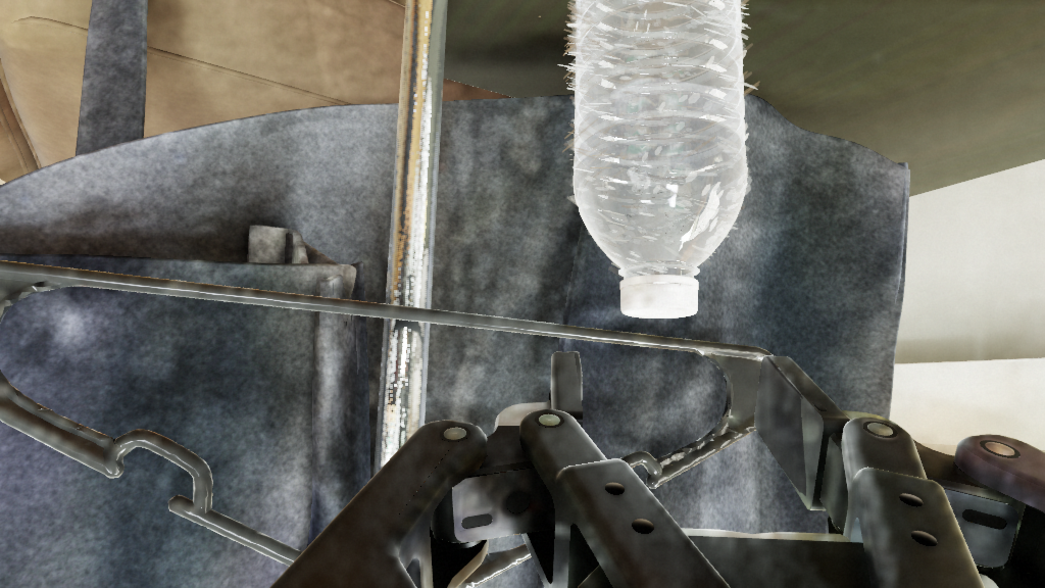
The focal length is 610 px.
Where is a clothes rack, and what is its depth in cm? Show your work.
Location: (418, 192)
Edge pixels: (396, 152), (438, 154)
Apparent size = √((438 - 396)² + (154 - 152)²) = 42 px
Physical size ≈ 2.3 cm
Distance = focal length × physical size / apparent size = 610 × 2.3 / 42 = 33.4 cm
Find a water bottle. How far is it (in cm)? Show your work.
Location: (652, 147)
Edge pixels: (571, 139), (745, 139)
Apparent size = 745 - 571 = 174 px
Physical size ≈ 6.3 cm
Distance = focal length × physical size / apparent size = 610 × 6.3 / 174 = 22.1 cm
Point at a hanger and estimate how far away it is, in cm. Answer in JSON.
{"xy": [743, 370], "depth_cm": 34.8}
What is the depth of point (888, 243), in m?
0.426
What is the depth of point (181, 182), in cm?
35.9
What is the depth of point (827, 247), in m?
0.423
